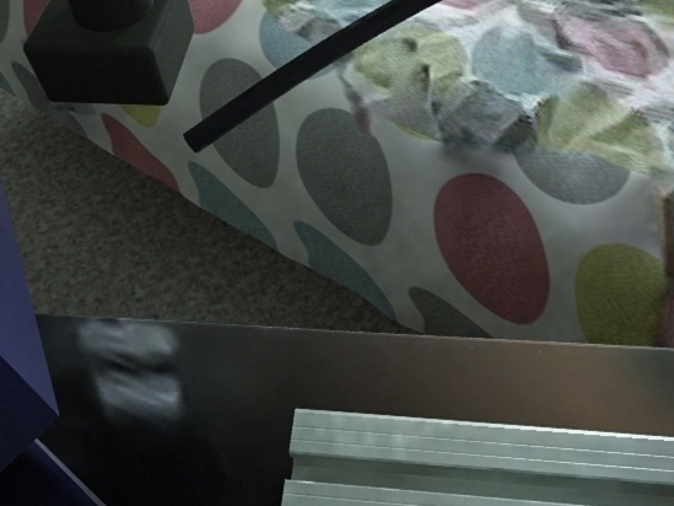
Tell me how far it is between the surface at [521, 429] and the surface at [36, 202]. Answer in mm. Answer in JSON.
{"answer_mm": 1230}
How far does the camera sit from the surface at [39, 504]? Answer in mm. Answer in JSON.
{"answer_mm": 163}
Please tell me the depth of the surface at [235, 59] as seen from the camera. Answer in mm. Answer in JSON.
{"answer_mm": 880}
Estimate the distance from the camera to the surface at [36, 202]. Answer in mm. Answer in JSON.
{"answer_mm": 1276}
